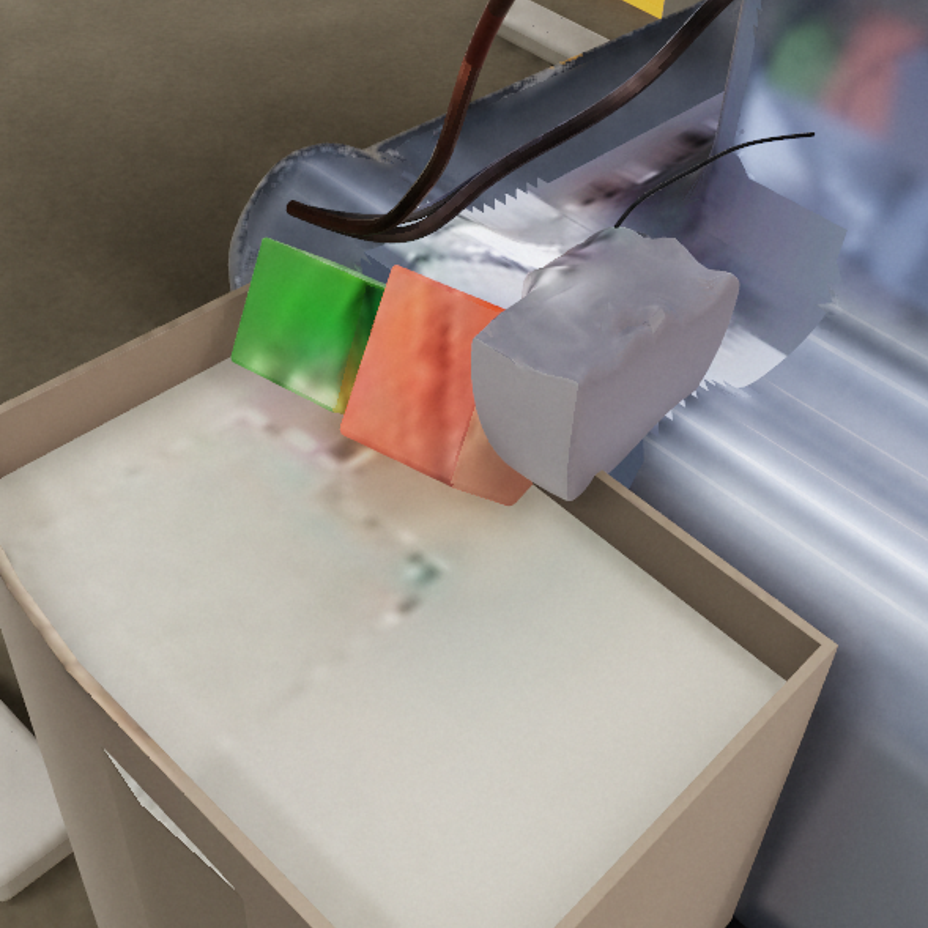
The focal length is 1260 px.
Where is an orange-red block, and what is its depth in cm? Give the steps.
Pixel: (438, 419)
Opposite edges: (428, 476), (487, 300)
Size in pixels = sqrt((487 - 428)^2 + (476 - 300)^2) = 186 px
True size: about 7.0 cm
Distance = focal length * true size / size in pixels = 1260 * 7.0 / 186 = 47.4 cm
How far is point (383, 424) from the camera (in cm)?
48.6
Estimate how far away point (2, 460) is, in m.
0.49
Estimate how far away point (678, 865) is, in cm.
42.5
